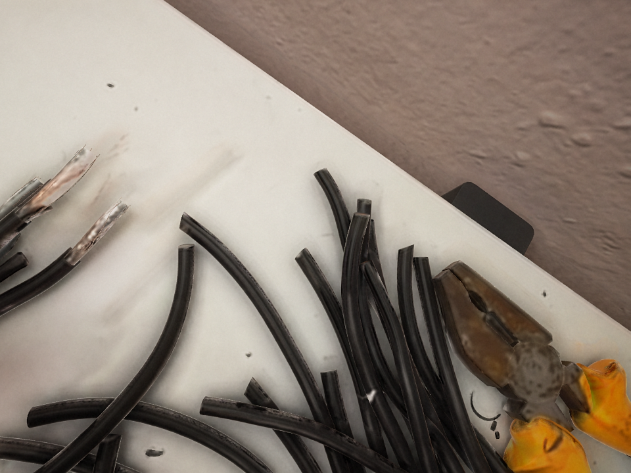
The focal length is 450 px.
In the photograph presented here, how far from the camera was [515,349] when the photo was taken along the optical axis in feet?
0.488

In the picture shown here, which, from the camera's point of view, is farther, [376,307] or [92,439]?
[376,307]

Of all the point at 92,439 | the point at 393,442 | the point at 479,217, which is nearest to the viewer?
the point at 92,439

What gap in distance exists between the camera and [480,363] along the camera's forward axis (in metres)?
0.145

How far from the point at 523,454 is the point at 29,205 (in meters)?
0.162

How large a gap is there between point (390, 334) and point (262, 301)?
4.1cm

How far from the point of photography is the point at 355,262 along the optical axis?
5.52 inches

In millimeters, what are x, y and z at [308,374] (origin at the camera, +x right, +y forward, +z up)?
(-2, 139, -43)

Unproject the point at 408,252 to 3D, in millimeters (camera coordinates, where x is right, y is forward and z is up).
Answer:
(32, 154, -6)

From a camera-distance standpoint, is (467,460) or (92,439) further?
(467,460)

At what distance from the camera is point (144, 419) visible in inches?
4.98

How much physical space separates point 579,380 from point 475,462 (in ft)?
0.148

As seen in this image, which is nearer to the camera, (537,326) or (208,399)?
(208,399)

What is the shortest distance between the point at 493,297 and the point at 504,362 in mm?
21

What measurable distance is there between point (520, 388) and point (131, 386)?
12.0 cm

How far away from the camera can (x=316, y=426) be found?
5.18 inches

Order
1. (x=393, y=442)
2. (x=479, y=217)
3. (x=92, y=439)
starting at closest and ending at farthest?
1. (x=92, y=439)
2. (x=393, y=442)
3. (x=479, y=217)

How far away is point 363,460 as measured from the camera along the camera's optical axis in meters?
0.131

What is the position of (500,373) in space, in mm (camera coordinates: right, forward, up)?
(60, 146, -44)

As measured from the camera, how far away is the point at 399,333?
0.453ft

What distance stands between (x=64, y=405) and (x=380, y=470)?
9.1 centimetres

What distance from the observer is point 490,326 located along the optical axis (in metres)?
0.149

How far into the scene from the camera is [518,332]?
0.150 metres
